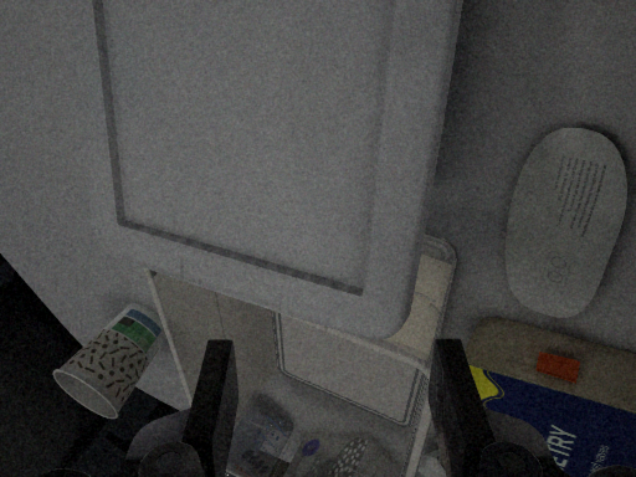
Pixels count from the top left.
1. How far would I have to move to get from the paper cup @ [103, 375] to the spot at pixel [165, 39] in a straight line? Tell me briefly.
Around 44.5cm, point to point.
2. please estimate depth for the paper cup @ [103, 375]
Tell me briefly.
Maybe 61.1cm.
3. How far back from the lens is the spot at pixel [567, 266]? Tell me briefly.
It's about 35.2cm away.
